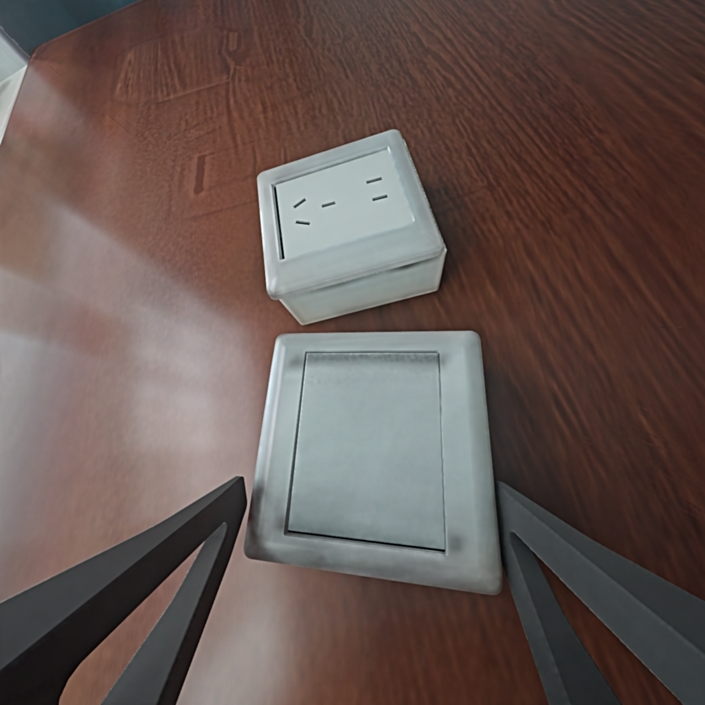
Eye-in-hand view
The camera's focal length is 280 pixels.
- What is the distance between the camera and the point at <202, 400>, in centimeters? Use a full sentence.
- The camera is separated from the point at <202, 400> by 16.8 centimetres.
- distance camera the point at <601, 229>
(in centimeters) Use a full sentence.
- The camera sees the point at <601, 229> at a depth of 15.8 centimetres.
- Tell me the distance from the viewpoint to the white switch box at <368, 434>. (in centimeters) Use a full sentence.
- The distance from the camera to the white switch box at <368, 434> comes out to 10.2 centimetres.
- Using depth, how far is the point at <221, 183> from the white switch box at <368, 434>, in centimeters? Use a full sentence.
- Measured in 3D, the distance from the point at <221, 183> to the white switch box at <368, 434> is 24.1 centimetres.
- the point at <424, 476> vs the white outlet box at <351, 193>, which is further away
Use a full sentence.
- Between the point at <424, 476> and the white outlet box at <351, 193>, the object deeper in the scene is the white outlet box at <351, 193>.
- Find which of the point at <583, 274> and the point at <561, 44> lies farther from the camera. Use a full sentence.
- Checking the point at <583, 274> against the point at <561, 44>, the farther from the camera turns out to be the point at <561, 44>.
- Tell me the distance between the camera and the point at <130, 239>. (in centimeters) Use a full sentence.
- Along the camera's viewing axis, the point at <130, 239> is 22.8 centimetres out.
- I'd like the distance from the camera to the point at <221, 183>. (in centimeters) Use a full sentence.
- Seen from the camera, the point at <221, 183> lies at a depth of 23.1 centimetres.
